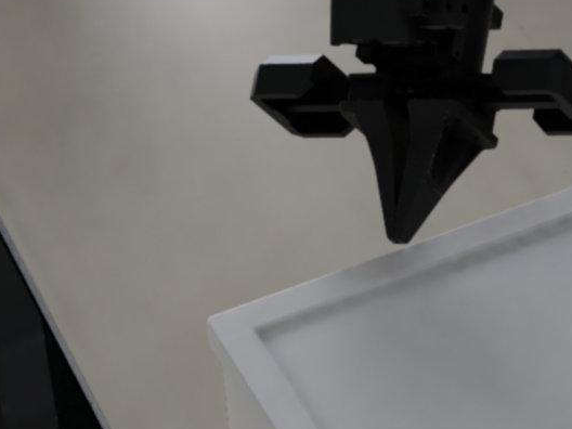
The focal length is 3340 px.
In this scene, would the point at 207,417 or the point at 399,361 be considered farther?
the point at 207,417

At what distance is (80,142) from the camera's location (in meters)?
2.262

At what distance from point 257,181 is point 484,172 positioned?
5.95 inches

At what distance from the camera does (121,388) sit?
2.087 meters

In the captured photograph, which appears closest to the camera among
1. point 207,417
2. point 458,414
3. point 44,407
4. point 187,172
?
point 458,414

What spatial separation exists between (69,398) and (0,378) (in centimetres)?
47.4

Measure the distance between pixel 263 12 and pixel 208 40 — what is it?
4.8cm

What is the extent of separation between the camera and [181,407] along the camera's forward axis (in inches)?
81.55

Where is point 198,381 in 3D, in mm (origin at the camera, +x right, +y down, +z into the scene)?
(-54, 105, 2087)

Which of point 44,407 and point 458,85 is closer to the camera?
point 458,85

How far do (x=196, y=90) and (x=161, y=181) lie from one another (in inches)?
3.71

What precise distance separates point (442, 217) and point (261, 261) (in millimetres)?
123

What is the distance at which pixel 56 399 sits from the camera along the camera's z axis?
10.299 ft

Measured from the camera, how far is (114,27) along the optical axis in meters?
2.350

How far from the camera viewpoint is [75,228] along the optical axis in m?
2.199

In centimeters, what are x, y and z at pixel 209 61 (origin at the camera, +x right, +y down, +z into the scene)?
(-5.3, -10.6, 231.7)

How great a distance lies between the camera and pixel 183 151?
2.249 meters

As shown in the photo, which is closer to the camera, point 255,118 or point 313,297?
point 313,297

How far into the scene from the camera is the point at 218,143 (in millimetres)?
2252

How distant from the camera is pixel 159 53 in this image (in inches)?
91.58

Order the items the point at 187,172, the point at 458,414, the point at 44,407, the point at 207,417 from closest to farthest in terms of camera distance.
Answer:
the point at 458,414 < the point at 207,417 < the point at 187,172 < the point at 44,407

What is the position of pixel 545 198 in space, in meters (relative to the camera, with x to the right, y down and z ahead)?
(0.143, -0.009, 1.841)

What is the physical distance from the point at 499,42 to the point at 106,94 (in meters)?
0.274
